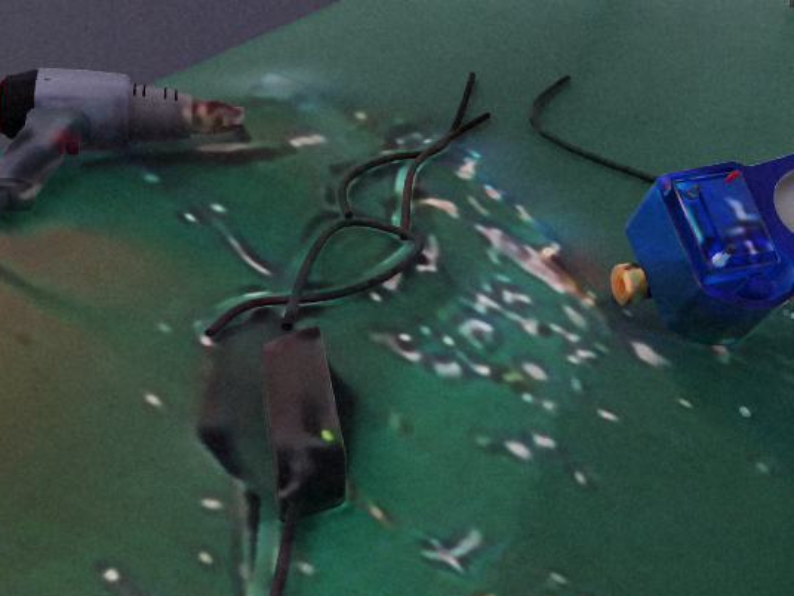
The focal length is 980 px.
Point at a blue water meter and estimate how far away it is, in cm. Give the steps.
Location: (732, 270)
Opposite edges: (702, 166), (702, 343)
Apparent span = 343 − 166 = 177 px
Real span ≈ 11.6 cm
Depth = focal length × real span ÷ apparent span = 980 × 11.6 ÷ 177 = 64.2 cm
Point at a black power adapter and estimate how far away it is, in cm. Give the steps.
Location: (305, 438)
Opposite edges: (266, 427), (339, 418)
Apparent span = √((339 − 266)² + (427 − 418)²) = 74 px
Real span ≈ 4.0 cm
Depth = focal length × real span ÷ apparent span = 980 × 4.0 ÷ 74 = 53.0 cm
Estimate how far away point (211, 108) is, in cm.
101.1
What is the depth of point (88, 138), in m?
0.984
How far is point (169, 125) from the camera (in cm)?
99.9
